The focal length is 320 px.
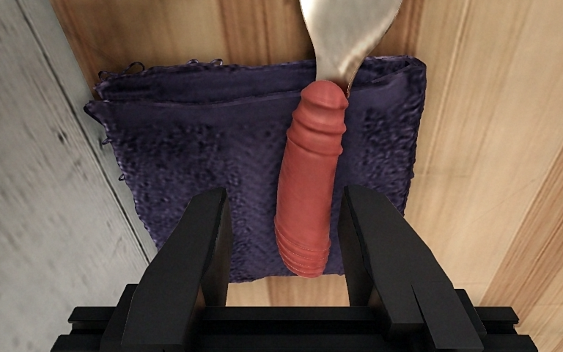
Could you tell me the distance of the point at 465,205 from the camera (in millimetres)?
138

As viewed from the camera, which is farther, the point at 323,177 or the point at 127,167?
the point at 127,167

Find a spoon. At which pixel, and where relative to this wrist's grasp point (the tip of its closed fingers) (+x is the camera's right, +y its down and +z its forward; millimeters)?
(337,49), offset (13, -48, -17)

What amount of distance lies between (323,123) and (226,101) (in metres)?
0.03

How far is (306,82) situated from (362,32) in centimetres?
2.4

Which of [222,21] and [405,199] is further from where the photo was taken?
[405,199]

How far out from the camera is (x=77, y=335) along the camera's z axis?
67mm

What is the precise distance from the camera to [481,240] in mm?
150

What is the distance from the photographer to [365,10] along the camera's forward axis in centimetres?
8.0

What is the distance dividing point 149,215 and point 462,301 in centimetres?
11.5

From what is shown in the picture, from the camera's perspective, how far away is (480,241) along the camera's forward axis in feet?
0.49

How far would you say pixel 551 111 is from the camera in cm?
11.1

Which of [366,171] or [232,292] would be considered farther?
[232,292]

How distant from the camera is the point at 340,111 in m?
0.09

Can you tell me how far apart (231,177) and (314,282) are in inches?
3.50

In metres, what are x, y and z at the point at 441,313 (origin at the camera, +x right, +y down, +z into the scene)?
(0.031, 0.027, 0.062)

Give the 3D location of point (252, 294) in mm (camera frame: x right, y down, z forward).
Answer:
(-17, 68, 183)

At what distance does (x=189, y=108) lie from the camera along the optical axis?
10.0cm
